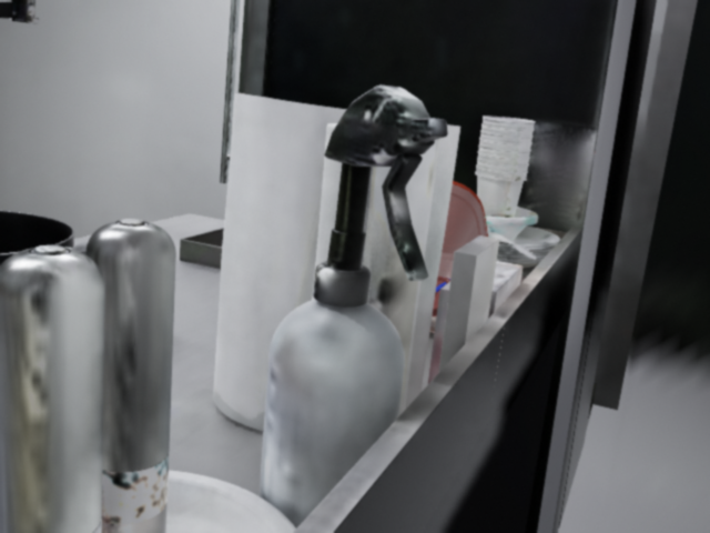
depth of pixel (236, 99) 669 millimeters
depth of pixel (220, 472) 601 millimeters
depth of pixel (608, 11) 1270 millimeters
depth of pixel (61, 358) 351 millimeters
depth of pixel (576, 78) 1310 millimeters
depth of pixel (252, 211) 654 millimeters
